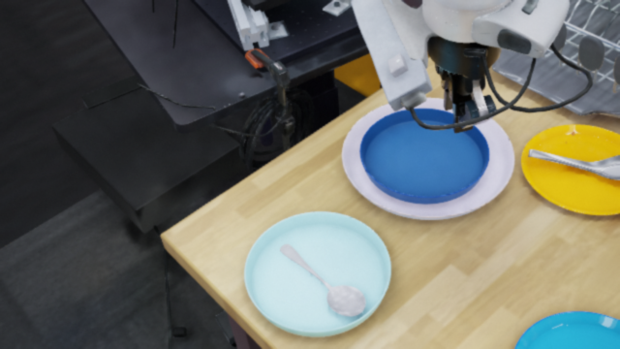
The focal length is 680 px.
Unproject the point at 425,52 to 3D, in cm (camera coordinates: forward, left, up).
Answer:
(63.6, -10.8, 11.3)

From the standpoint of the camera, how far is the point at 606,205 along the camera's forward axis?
3.008ft

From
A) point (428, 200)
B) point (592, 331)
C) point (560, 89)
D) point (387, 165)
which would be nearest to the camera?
point (592, 331)

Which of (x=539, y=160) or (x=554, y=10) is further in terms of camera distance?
(x=539, y=160)

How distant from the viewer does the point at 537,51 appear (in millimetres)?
606

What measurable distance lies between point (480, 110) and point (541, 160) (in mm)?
332

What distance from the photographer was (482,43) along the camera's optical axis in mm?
627

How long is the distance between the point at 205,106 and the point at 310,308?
0.378 metres

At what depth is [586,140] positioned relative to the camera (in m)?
1.005

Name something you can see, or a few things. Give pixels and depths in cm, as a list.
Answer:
- silver spoon [351, 304]: 83.6 cm
- light turquoise plate [360, 251]: 89.5 cm

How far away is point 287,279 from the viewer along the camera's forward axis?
34.33 inches

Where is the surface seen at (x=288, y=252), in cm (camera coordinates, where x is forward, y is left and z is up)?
(89.9, 2.9, -10.3)

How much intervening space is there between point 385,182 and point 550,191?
227 millimetres

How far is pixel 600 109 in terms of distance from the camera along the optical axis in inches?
40.39

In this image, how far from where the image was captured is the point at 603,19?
1.163 meters

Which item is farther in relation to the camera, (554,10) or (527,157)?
(527,157)

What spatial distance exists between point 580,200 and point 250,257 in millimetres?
451

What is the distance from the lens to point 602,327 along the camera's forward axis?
791 millimetres
